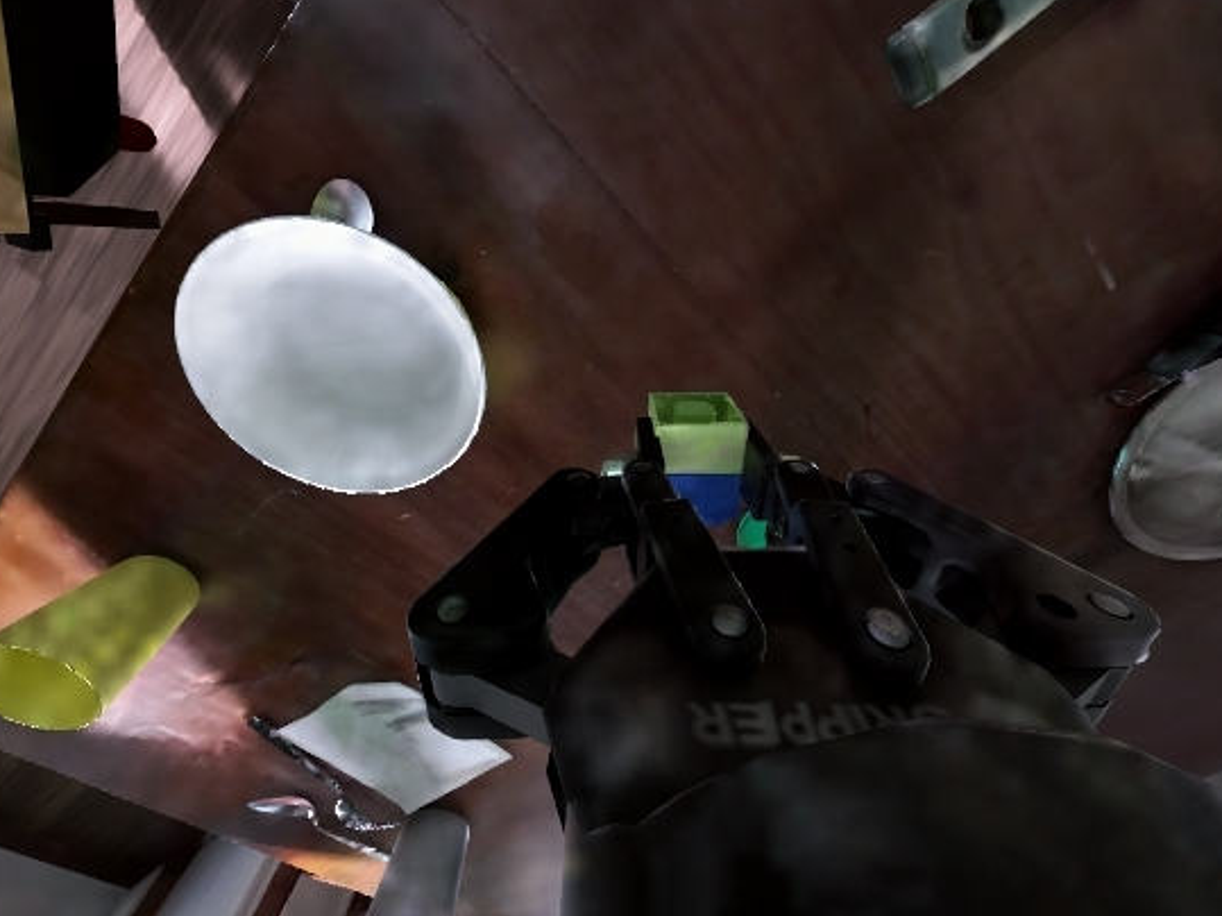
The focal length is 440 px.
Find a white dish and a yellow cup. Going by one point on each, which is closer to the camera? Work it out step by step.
White dish: at (307, 366), depth ≈ 23.5 cm
Yellow cup: at (57, 692), depth ≈ 28.5 cm
Compare the depths: 23.5 < 28.5
Closer: white dish
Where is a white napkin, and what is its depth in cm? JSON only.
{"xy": [359, 717], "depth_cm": 40.0}
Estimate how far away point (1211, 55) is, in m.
0.213
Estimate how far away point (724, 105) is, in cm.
21.9
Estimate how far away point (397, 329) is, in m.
0.229
